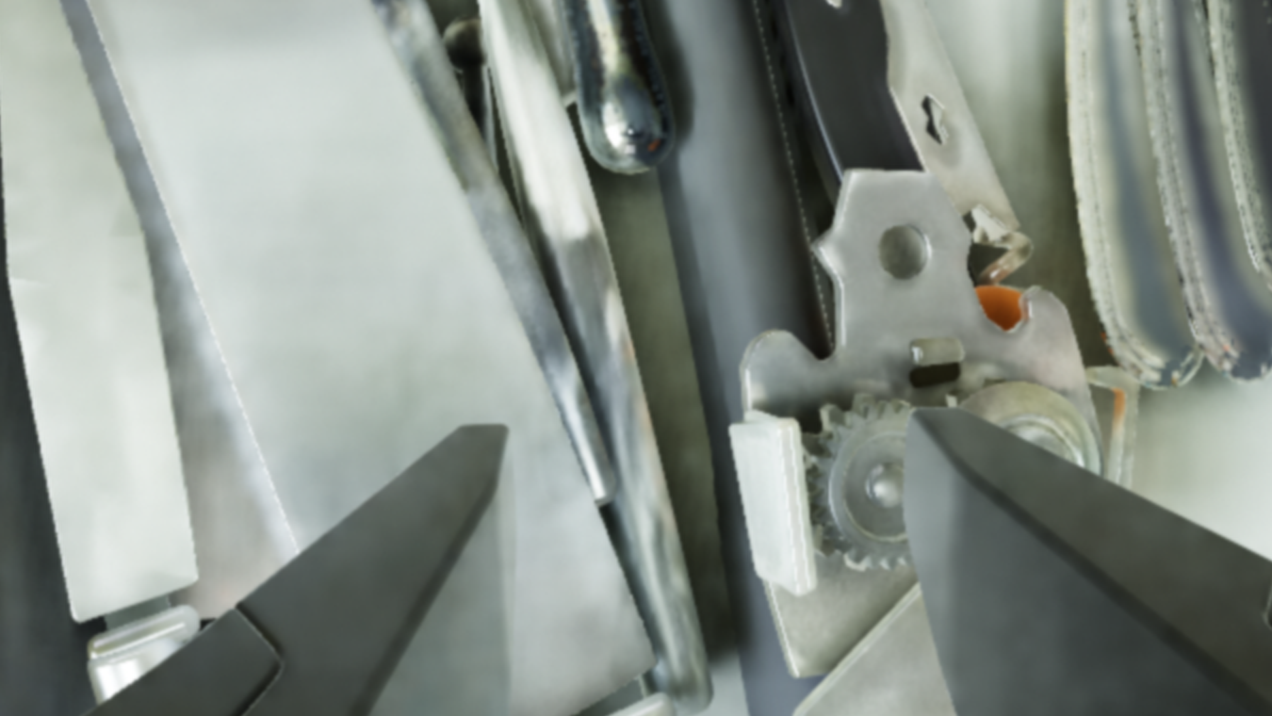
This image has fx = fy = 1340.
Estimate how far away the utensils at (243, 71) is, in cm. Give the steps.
Physical size: about 3.6 cm
Endpoints: (130, 117), (379, 17)
Size in pixels = sqrt((379 - 130)^2 + (117 - 17)^2) = 268 px
Depth = focal length * physical size / size in pixels = 1340 * 3.6 / 268 = 18.0 cm
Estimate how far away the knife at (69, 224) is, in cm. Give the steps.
Physical size: about 1.6 cm
Endpoints: (6, 235), (136, 213)
Size in pixels = sqrt((136 - 6)^2 + (235 - 213)^2) = 132 px
Depth = focal length * physical size / size in pixels = 1340 * 1.6 / 132 = 16.2 cm
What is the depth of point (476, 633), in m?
0.084
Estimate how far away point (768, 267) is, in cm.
19.4
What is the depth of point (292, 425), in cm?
17.3
